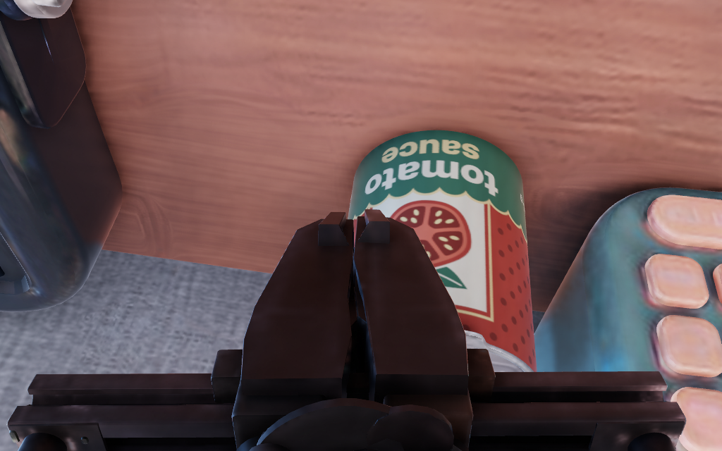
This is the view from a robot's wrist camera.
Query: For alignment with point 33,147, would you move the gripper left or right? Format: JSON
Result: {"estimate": "left"}
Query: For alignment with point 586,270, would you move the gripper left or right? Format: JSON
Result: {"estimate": "right"}
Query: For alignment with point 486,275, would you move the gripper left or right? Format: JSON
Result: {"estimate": "right"}
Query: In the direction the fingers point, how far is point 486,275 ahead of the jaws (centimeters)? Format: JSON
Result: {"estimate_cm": 3.6}
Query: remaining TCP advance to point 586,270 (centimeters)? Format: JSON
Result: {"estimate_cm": 5.7}
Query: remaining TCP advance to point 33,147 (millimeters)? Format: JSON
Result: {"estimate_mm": 62}
